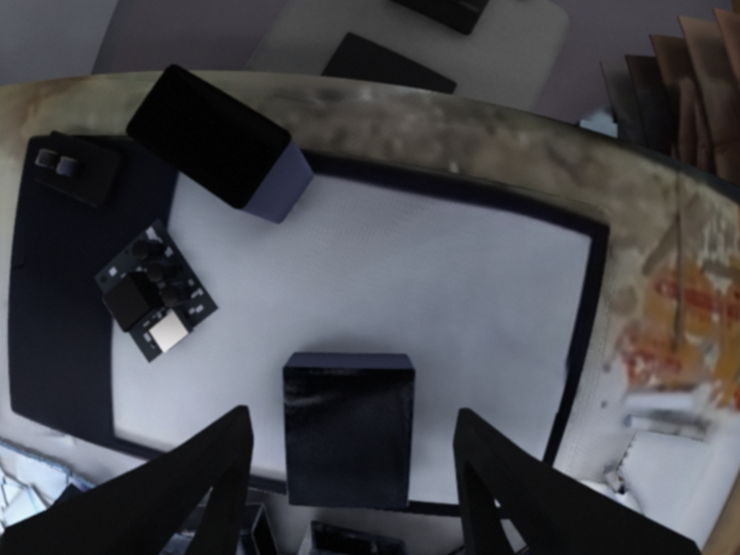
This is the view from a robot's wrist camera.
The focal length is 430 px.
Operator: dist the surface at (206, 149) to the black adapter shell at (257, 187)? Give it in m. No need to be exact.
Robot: 0.06
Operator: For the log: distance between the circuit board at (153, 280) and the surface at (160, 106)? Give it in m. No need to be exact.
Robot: 0.06
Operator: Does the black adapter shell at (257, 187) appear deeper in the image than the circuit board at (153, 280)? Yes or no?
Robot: No.
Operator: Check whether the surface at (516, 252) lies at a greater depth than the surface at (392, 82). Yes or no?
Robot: No.
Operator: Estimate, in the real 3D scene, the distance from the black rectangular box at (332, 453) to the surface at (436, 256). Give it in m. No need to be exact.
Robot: 0.08
